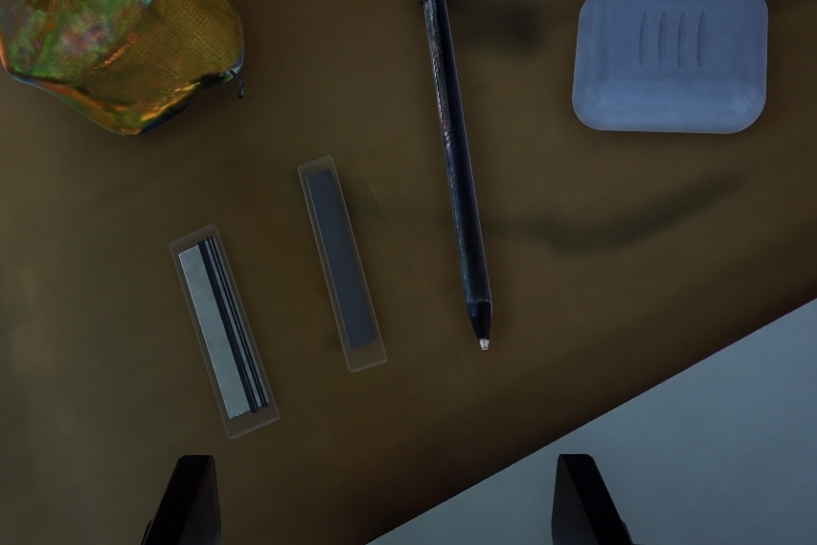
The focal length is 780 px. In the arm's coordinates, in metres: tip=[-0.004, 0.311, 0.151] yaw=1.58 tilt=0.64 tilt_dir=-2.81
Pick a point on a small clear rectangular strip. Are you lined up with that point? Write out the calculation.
Small clear rectangular strip: pixel (219, 302)
Where the gripper would land, going straight down: (428, 476)
Error right in the image ≈ -0.064 m
Error up in the image ≈ 0.052 m
Image right, in the arm's axes = (cos(yaw), sin(yaw)) = (cos(1.58), sin(1.58)) = (-0.009, 1.000)
Image up, in the arm's axes = (-sin(yaw), cos(yaw)) = (-1.000, -0.009)
Move = error right × image right + error up × image up = -0.064 × (-0.009, 1.000) + 0.052 × (-1.000, -0.009) = (-0.051, -0.064) m
Target = tip + move = (-0.004, 0.311) + (-0.051, -0.064) = (-0.055, 0.247) m
Length of the move = √((-0.051)² + (-0.064)²) = 0.082 m
Lined up (within 0.02 m)? 0.082 ≥ 0.02, so no
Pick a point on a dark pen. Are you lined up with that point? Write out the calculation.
Dark pen: pixel (446, 69)
Where the gripper would land, going straight down: (428, 476)
Error right in the image ≈ 0.009 m
Error up in the image ≈ 0.121 m
Image right, in the arm's axes = (cos(yaw), sin(yaw)) = (cos(1.58), sin(1.58)) = (-0.009, 1.000)
Image up, in the arm's axes = (-sin(yaw), cos(yaw)) = (-1.000, -0.009)
Move = error right × image right + error up × image up = 0.009 × (-0.009, 1.000) + 0.121 × (-1.000, -0.009) = (-0.121, 0.008) m
Target = tip + move = (-0.004, 0.311) + (-0.121, 0.008) = (-0.125, 0.319) m
Length of the move = √((-0.121)² + 0.008²) = 0.121 m
Lined up (within 0.02 m)? 0.121 ≥ 0.02, so no
